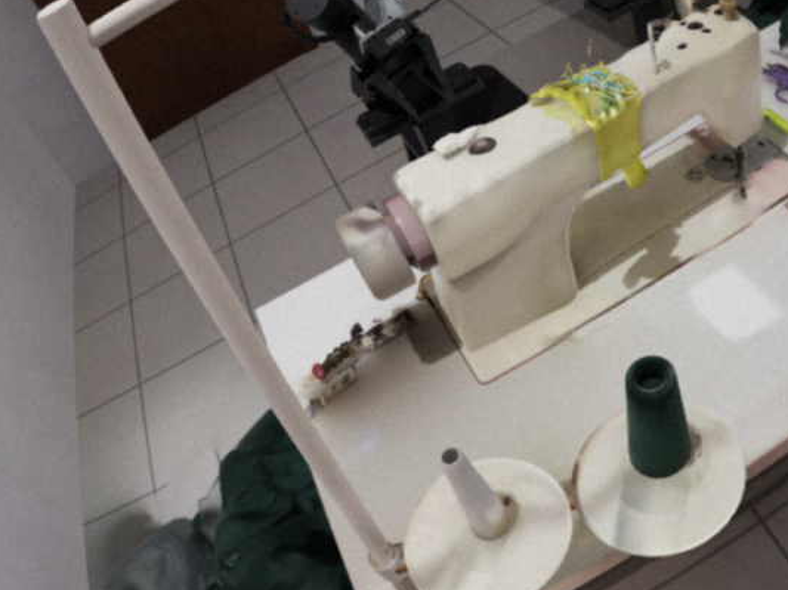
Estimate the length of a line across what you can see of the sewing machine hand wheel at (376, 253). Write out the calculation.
Physical size ≈ 9.4 cm
Endpoints: (352, 210), (398, 292)
Size in pixels = √((398 - 352)² + (292 - 210)²) = 94 px
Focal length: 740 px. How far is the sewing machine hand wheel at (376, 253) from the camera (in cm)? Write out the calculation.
Depth = focal length × physical size / size in pixels = 740 × 9.4 / 94 = 74.0 cm
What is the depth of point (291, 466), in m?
1.51
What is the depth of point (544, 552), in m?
0.49
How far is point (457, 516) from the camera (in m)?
0.54
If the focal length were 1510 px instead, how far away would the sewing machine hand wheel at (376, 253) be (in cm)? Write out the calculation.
Depth = focal length × physical size / size in pixels = 1510 × 9.4 / 94 = 151.0 cm
